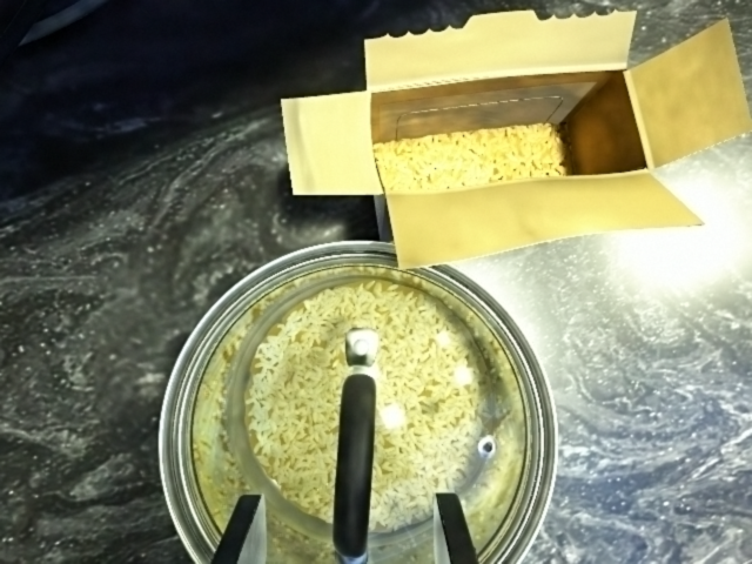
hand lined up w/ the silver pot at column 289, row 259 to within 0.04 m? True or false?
False

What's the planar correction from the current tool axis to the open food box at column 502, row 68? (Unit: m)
Right by 0.059 m, up by 0.144 m

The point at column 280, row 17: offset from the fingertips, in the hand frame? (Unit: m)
Left by 0.057 m, up by 0.211 m, forward by 0.229 m

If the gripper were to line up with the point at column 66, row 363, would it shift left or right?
Left

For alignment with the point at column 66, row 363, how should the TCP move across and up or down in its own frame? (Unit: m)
Left by 0.190 m, down by 0.013 m

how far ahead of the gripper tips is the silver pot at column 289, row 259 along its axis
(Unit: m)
0.089 m

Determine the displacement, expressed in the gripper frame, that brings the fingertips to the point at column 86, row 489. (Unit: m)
Left by 0.174 m, down by 0.088 m, forward by 0.150 m

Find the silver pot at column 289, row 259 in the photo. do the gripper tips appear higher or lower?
Lower

